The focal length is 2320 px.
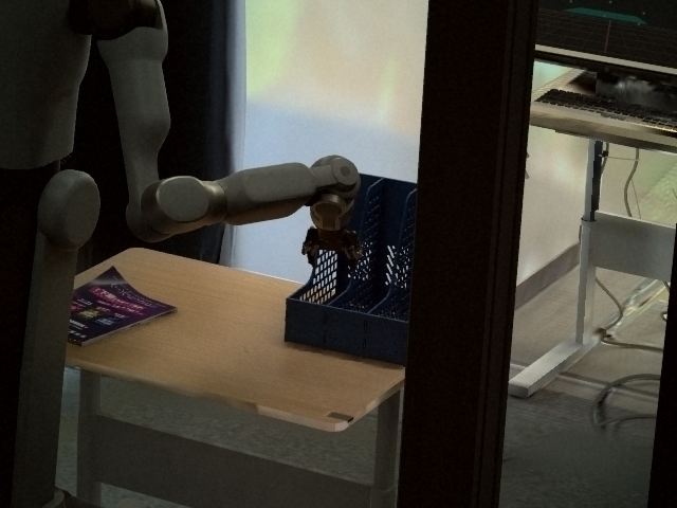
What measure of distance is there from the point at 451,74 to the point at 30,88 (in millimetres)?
1656

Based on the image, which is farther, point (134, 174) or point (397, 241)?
point (397, 241)

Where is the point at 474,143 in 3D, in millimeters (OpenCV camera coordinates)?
(143, -116, 2438)

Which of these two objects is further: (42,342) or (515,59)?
(42,342)

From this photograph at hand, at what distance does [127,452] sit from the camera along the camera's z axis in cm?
471.9

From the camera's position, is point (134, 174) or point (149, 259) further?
point (149, 259)

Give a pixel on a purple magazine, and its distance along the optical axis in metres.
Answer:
(120, 304), 4.543 metres

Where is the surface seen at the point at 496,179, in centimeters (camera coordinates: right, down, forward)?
(16.7, -7.9, 244.3)

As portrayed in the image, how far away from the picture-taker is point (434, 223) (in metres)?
2.490

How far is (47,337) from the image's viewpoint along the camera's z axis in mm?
4130

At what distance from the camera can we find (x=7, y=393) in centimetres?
411.8

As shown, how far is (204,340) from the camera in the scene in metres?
4.413

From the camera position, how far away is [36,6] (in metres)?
3.884

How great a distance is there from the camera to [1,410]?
4130 mm

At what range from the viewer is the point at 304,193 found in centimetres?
396.9

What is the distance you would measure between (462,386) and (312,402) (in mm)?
1640

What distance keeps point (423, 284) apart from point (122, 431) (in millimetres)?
2286

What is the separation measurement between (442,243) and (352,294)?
6.550 ft
